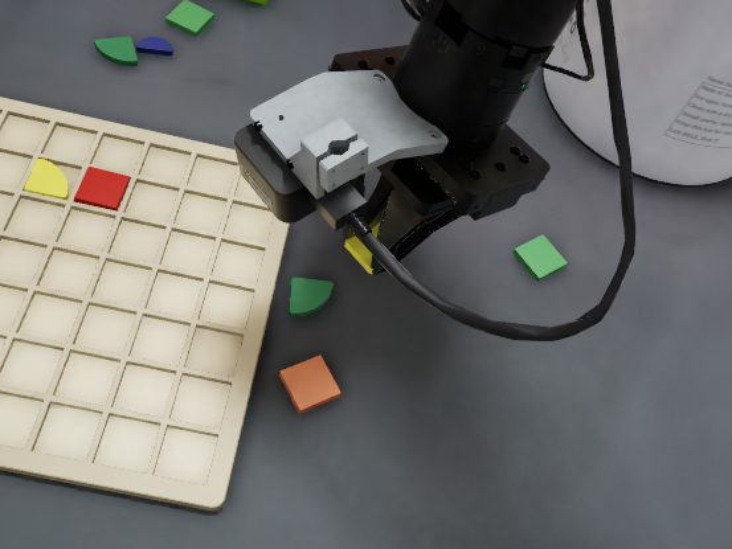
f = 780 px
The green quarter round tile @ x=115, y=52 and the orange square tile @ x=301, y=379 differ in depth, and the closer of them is the orange square tile.
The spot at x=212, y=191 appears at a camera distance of 19.0 in.
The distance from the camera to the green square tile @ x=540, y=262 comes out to 19.6 in.
